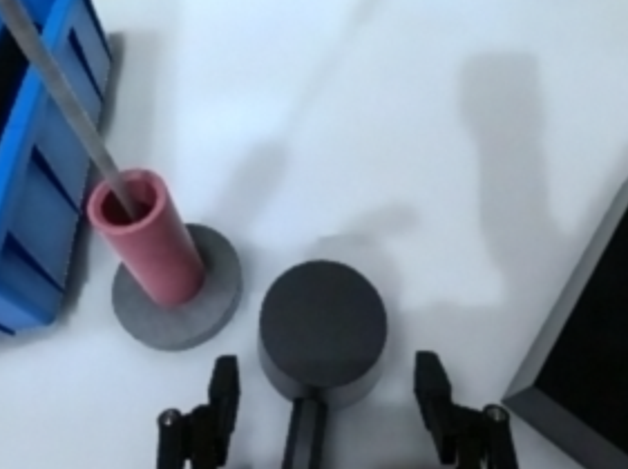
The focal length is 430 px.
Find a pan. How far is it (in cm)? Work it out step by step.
Pixel: (316, 333)
Opposite edges: (266, 375), (386, 353)
Apparent size = sqrt((386 - 266)^2 + (375 - 353)^2) = 122 px
Physical size: about 5.0 cm
Distance = focal length * physical size / apparent size = 430 * 5.0 / 122 = 17.6 cm
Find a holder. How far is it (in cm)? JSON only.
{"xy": [193, 269], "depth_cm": 18.7}
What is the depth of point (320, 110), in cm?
28.7
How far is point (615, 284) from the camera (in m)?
0.17
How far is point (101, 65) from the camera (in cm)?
31.0
